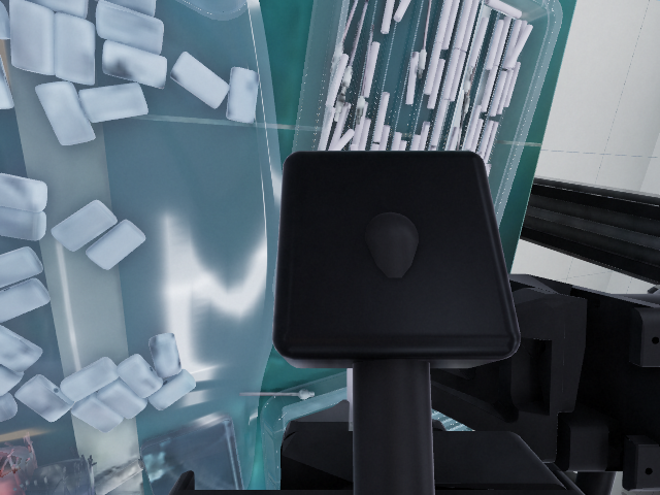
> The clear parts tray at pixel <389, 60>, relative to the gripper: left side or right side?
Right.
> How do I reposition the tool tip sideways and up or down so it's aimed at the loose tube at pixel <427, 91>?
Right 0.070 m / up 0.205 m.
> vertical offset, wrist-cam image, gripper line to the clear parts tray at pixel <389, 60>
Up 0.223 m.
